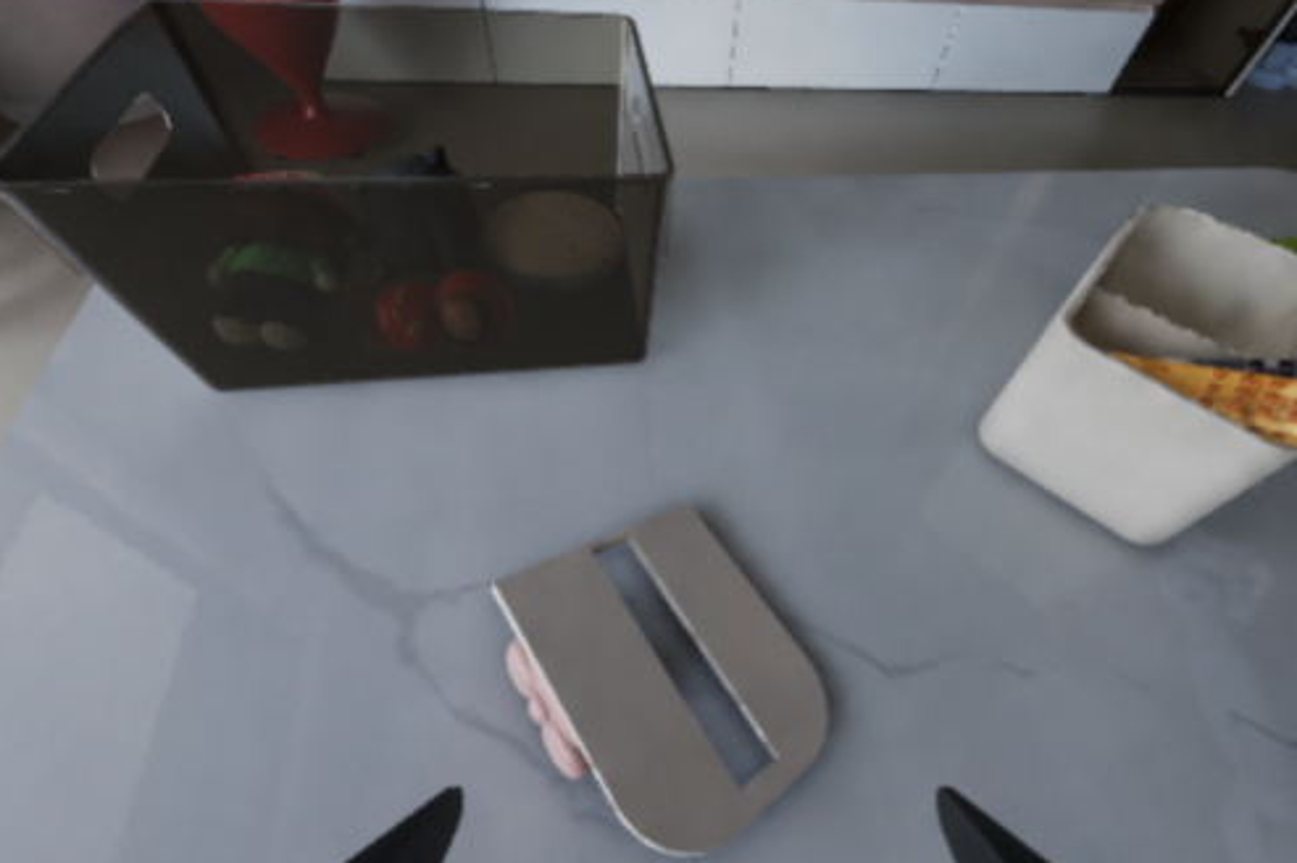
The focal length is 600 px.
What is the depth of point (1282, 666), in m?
0.321
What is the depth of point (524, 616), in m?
0.261
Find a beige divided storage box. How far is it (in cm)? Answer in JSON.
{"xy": [1198, 293], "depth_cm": 44.3}
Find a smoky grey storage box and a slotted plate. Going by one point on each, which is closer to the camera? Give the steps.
Smoky grey storage box: at (548, 230), depth ≈ 29.9 cm
Slotted plate: at (624, 727), depth ≈ 24.4 cm
Depths: 24.4 < 29.9
Closer to the camera: slotted plate
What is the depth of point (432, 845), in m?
0.094
